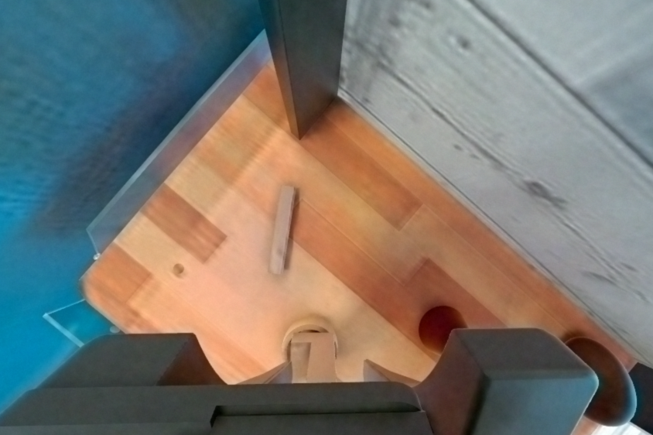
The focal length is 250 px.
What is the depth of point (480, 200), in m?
0.175
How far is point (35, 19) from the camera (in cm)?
13.3
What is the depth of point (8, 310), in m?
0.247
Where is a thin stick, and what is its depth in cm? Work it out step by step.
Pixel: (281, 228)
Endpoints: (274, 273), (288, 185)
Apparent size = sqrt((288 - 274)**2 + (273 - 185)**2) = 89 px
True size ~ 6.6 cm
Depth = focal length * true size / apparent size = 250 * 6.6 / 89 = 18.5 cm
